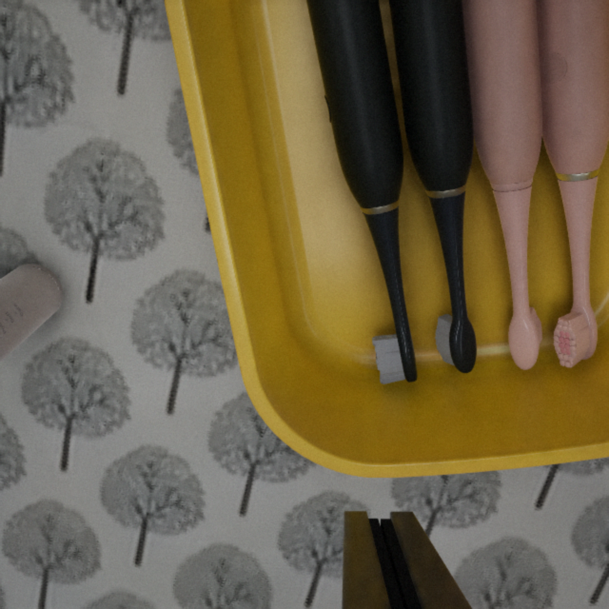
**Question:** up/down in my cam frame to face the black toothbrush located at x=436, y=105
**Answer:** up

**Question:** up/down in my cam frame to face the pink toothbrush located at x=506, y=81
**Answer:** up

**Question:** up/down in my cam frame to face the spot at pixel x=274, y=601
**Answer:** down

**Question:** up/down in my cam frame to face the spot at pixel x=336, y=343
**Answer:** up

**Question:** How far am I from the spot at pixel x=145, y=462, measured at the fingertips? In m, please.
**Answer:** 0.218

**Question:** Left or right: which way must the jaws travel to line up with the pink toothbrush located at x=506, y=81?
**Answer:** right

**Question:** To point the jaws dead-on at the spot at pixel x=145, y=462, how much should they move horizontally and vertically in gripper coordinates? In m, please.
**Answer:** left: 0.089, then down: 0.034

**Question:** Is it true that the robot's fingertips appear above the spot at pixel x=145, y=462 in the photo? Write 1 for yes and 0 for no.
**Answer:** 0

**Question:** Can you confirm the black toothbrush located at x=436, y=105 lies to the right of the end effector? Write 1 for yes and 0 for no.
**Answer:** 1

